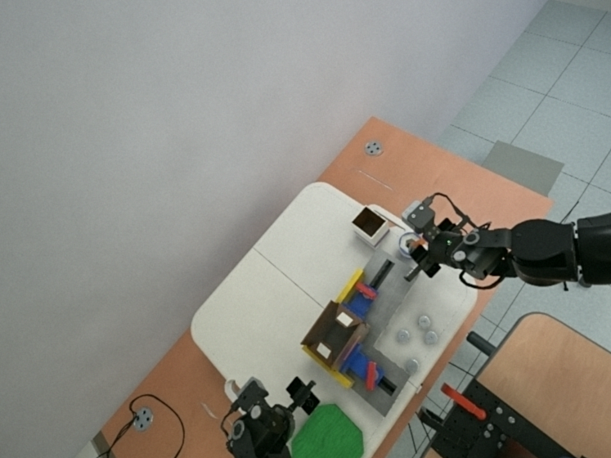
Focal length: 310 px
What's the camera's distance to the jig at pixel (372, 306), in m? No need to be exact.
0.63 meters

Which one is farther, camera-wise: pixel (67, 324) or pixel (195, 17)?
pixel (67, 324)

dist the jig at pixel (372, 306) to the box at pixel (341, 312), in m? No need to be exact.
0.09 meters

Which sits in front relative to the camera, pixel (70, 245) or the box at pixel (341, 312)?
the box at pixel (341, 312)

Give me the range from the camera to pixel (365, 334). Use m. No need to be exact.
0.59 meters

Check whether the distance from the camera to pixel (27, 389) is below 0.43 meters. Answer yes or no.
no

